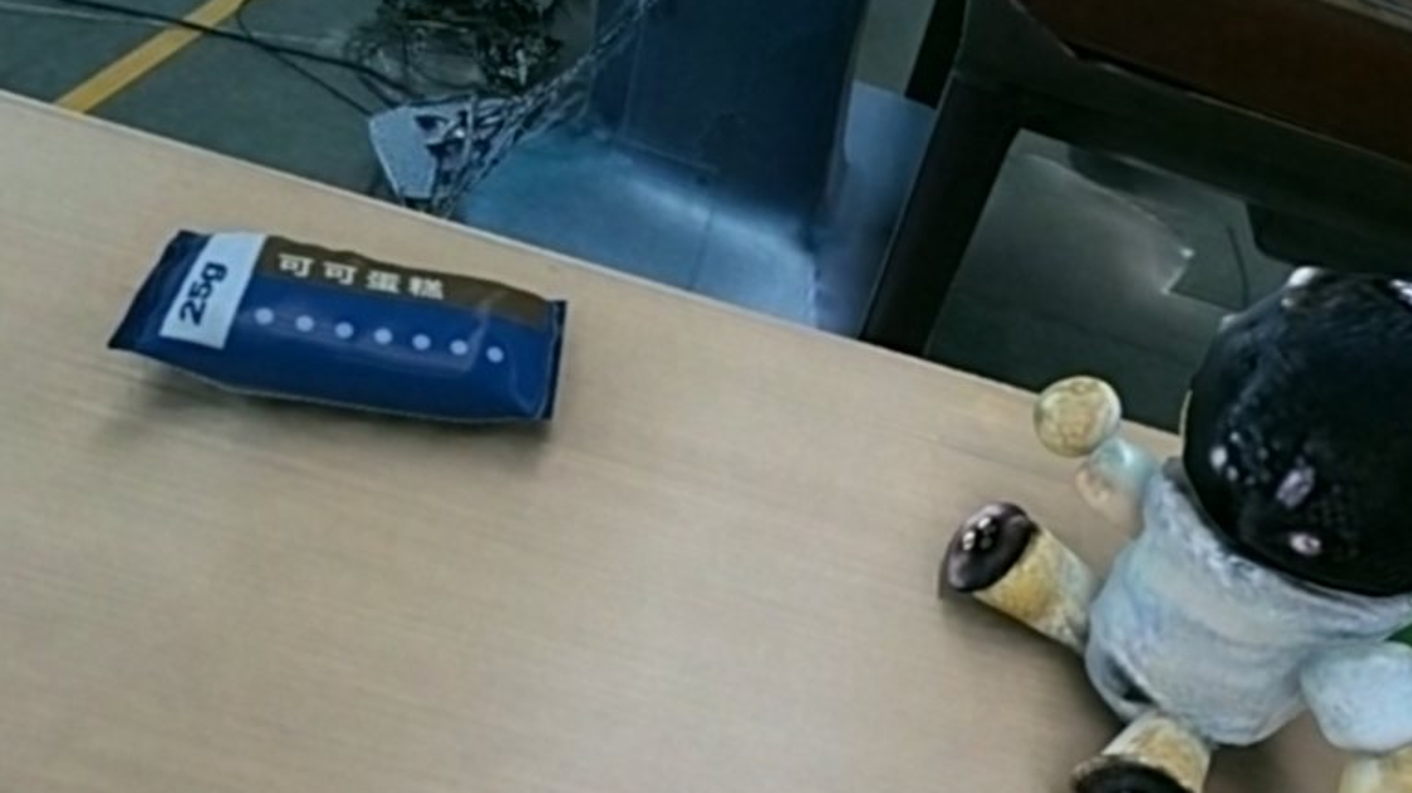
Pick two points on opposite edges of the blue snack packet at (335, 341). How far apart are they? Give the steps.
True size ≈ 4.8 cm
Edge pixels: (327, 402), (348, 250)
Size in the image = sqrt((348 - 327)^2 + (402 - 250)^2) = 153 px
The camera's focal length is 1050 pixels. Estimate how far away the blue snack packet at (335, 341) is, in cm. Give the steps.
Depth = focal length * true size / size in the image = 1050 * 4.8 / 153 = 32.9 cm
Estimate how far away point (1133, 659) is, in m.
0.291
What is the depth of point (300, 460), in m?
0.307
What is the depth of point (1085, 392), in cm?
30.0
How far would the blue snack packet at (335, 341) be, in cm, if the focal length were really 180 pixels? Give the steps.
Depth = focal length * true size / size in the image = 180 * 4.8 / 153 = 5.6 cm
